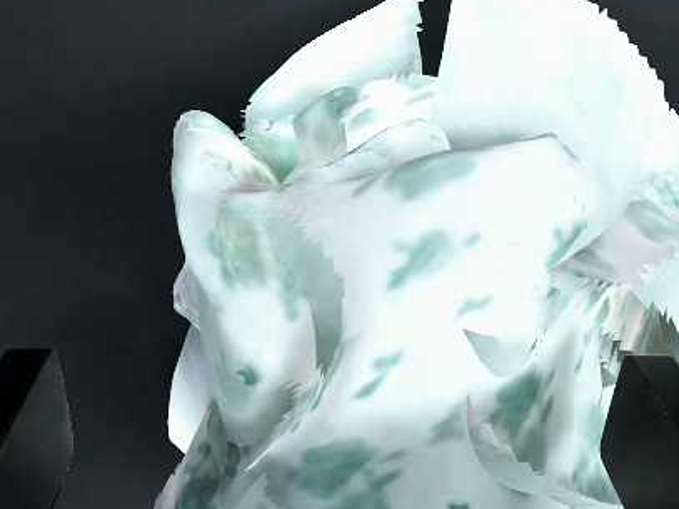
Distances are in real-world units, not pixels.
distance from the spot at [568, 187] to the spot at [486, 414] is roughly 0.035 m
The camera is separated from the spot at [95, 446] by 0.204 m.
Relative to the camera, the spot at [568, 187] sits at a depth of 0.095 m.
